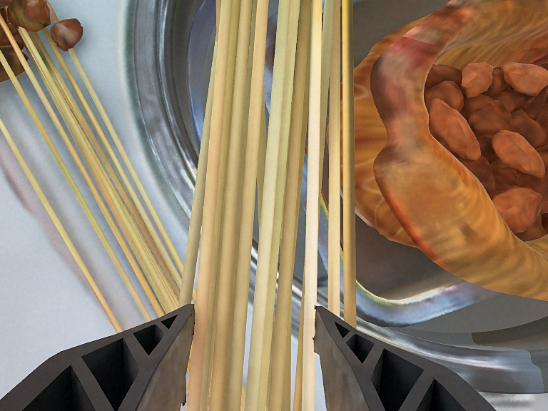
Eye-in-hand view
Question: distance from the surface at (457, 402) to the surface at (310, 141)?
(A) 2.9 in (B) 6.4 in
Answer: A

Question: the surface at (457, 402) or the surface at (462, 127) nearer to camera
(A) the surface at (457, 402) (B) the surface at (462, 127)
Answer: A

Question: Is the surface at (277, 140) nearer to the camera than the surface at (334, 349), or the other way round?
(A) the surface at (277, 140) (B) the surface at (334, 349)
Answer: B

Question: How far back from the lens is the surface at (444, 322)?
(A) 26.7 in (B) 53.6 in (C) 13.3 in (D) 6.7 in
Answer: C

